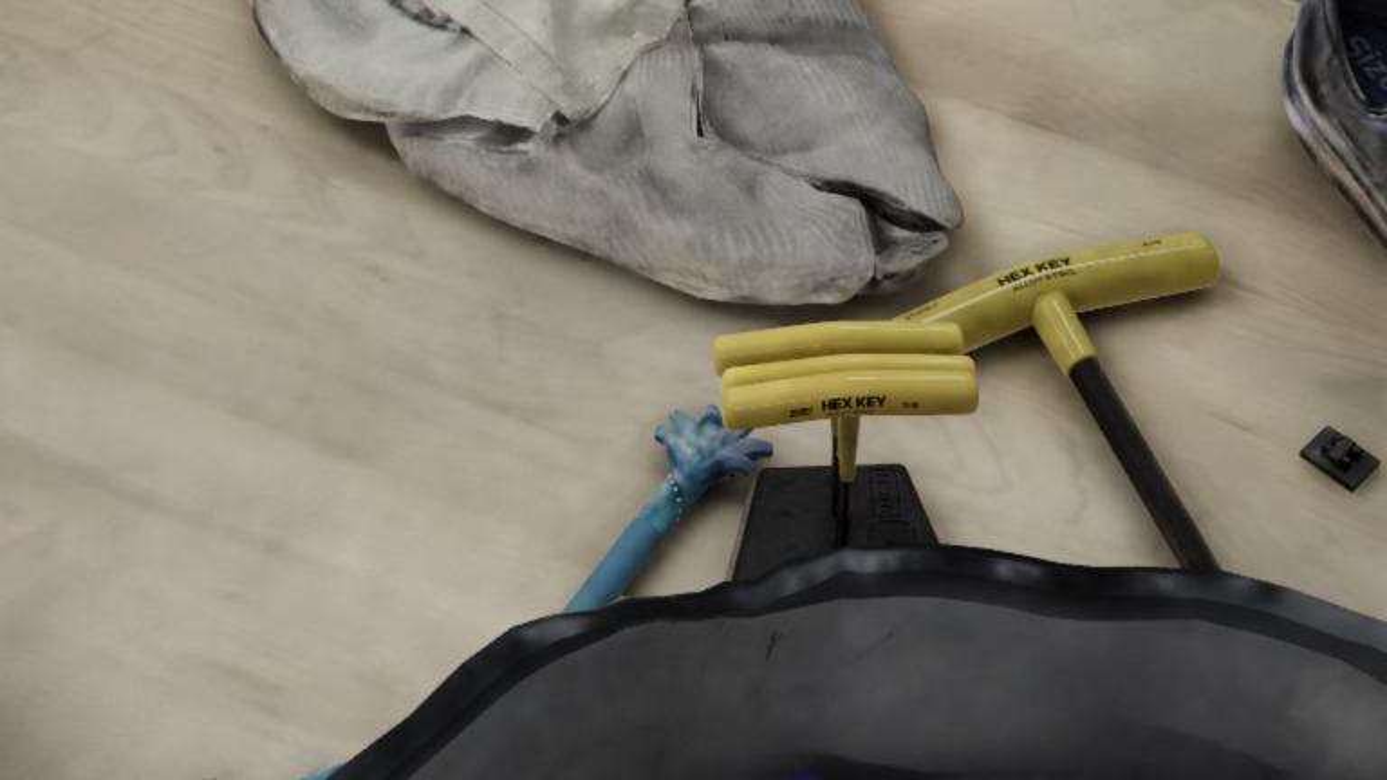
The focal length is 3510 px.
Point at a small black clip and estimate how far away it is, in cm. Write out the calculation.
Pixel: (1326, 445)
Edges: (1313, 438), (1366, 478)
Apparent span = sqrt((1366 - 1313)^2 + (478 - 438)^2) = 66 px
Real span: about 2.3 cm
Depth = focal length * real span / apparent span = 3510 * 2.3 / 66 = 122.3 cm
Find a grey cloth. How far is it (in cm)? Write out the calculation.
Pixel: (813, 188)
Edges: (399, 152), (935, 152)
Apparent span = 935 - 399 = 536 px
Real span: about 19.9 cm
Depth = focal length * real span / apparent span = 3510 * 19.9 / 536 = 130.3 cm
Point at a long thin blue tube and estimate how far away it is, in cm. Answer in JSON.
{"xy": [708, 448], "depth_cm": 120.9}
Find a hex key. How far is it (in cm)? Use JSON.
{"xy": [887, 390], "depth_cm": 108.2}
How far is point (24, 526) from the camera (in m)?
1.21
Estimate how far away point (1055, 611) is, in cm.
81.1
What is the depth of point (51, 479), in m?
1.22
